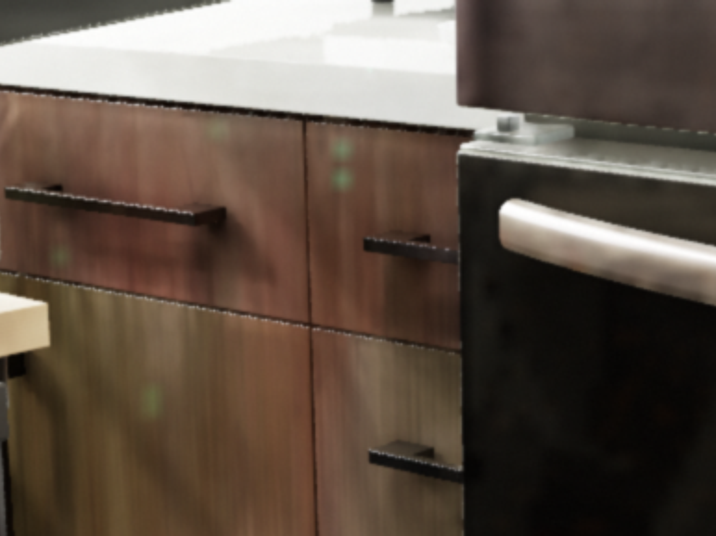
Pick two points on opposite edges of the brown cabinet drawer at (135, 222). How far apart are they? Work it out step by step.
Real size ≈ 15.7 cm
Edge pixels: (129, 291), (148, 100)
Size in the image = √((148 - 129)² + (291 - 100)²) = 192 px
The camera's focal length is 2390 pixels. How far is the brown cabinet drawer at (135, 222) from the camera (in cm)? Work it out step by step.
Depth = focal length · real size / size in the image = 2390 · 15.7 / 192 = 195.4 cm
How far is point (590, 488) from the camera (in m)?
1.223
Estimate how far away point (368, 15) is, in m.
2.008
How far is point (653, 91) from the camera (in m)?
1.137
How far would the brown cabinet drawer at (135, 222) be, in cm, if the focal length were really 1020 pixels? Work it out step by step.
Depth = focal length · real size / size in the image = 1020 · 15.7 / 192 = 83.4 cm
